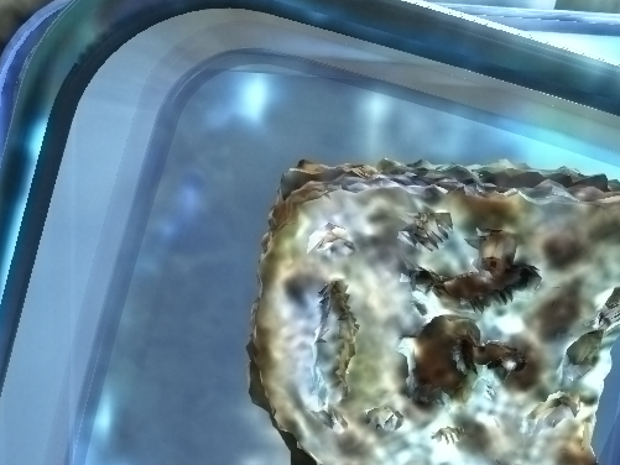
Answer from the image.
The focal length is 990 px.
[request] how far away is pixel x=443, y=172 from the camera in this shot
Roughly is fine. Say it as you would aloud.
[reply] Eight inches.
[request] How far is pixel x=598, y=36 from me, looking through this camera? Roughly is fine. Say it as you would aloud.
[reply] Eight inches.
[request] what is distance of pixel x=525, y=196 to the camera
Roughly is fine. Say it as you would aloud.
[reply] Seven inches.
[request] Pixel x=598, y=36 from pixel x=375, y=379, distance? Roughly is fine. Say it as you would aloud.
[reply] Three inches.
[request] Checking: how far is pixel x=375, y=379 from my camera right now? Roughly is fine. Say it as you would aloud.
[reply] Eight inches.
[request] Calculate the distance from pixel x=530, y=386 to pixel x=525, y=252. Roughly is fine. Say it as you would aloud.
[reply] One inch.
[request] Q: distance between pixel x=525, y=196 and pixel x=516, y=333? Roughly is fine. Say it as you would aloud.
[reply] One inch.
